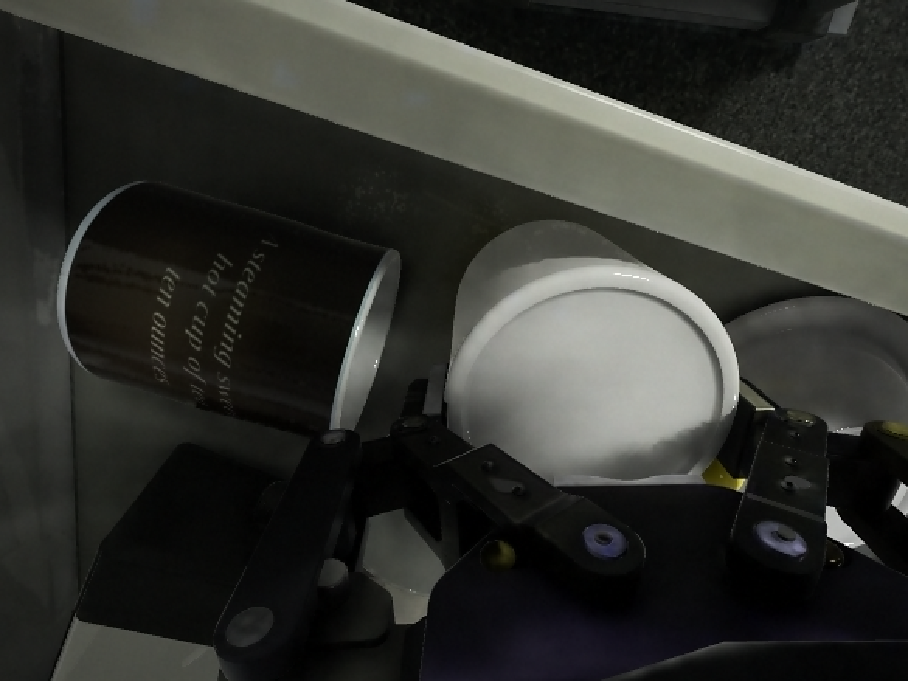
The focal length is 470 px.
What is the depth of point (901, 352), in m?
0.245
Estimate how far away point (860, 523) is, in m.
0.110
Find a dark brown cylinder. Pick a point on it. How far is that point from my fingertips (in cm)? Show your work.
Where the fingertips would meet: pixel (563, 374), depth ≈ 16.9 cm
Dark brown cylinder: pixel (145, 303), depth ≈ 15.8 cm
Ahead = object depth - fingertip depth = 15.8 - 16.9 = -1.1 cm
Right of the fingertips ≈ -14.2 cm
Down from the fingertips ≈ -2.4 cm
Total distance = √(ahead² + right² + down²) = √((-1.1)² + (-14.2)² + (-2.4)²) = 14.4 cm
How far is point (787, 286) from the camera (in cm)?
23.8
